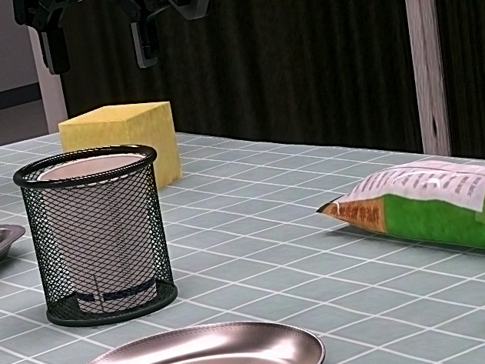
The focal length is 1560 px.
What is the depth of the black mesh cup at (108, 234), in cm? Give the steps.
Real span ≈ 8.2 cm
Opposite edges: (34, 247), (162, 225)
Span in pixels = √((162 - 34)² + (247 - 225)²) = 130 px
Distance = focal length × real span / span in pixels = 1560 × 8.2 / 130 = 98.4 cm
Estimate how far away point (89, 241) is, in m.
0.973
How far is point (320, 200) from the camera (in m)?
1.209
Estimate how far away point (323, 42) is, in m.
1.883
